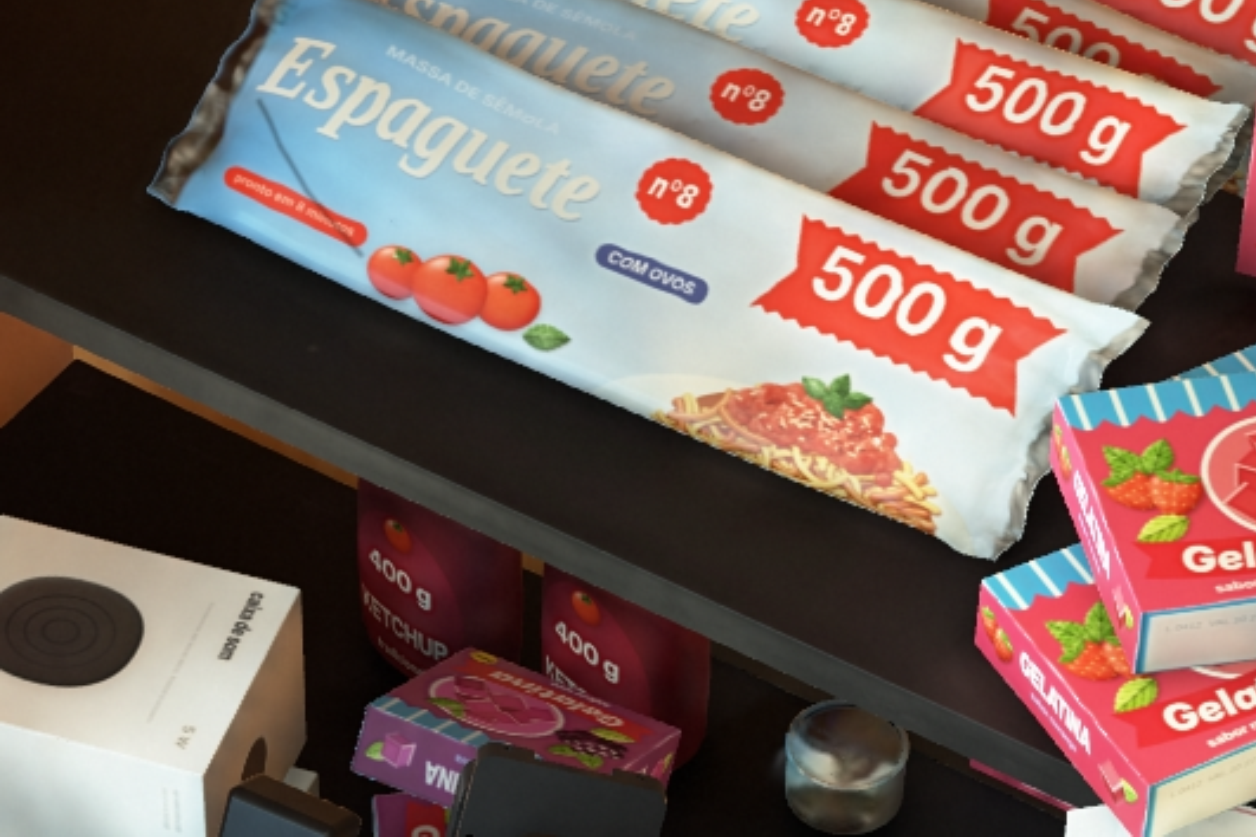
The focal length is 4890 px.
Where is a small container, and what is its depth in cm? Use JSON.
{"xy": [857, 797], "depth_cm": 183.5}
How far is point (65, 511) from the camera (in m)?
1.97
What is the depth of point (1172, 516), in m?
1.36
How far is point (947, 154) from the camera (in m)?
1.49
